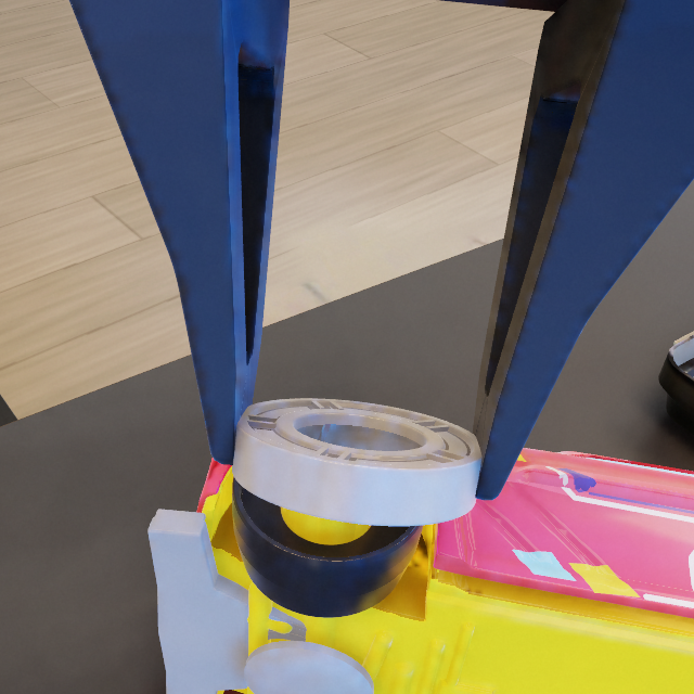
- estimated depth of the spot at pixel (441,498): 13.1 centimeters.
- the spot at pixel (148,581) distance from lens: 30.3 centimeters.
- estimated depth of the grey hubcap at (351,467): 12.5 centimeters.
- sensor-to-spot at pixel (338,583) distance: 19.0 centimeters.
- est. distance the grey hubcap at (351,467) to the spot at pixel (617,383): 29.7 centimeters.
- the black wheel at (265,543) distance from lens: 18.9 centimeters.
